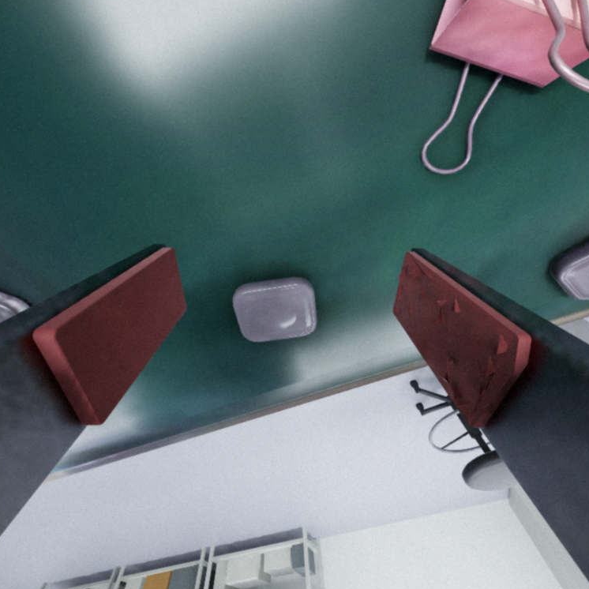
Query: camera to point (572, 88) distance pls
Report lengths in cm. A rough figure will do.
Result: 11 cm.
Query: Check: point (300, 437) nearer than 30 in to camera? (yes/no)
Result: No.
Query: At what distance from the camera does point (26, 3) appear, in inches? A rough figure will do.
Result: 3 in.
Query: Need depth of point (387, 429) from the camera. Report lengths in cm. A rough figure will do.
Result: 160 cm.
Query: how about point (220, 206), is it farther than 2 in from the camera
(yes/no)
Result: Yes.
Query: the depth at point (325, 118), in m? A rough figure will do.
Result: 0.11 m.
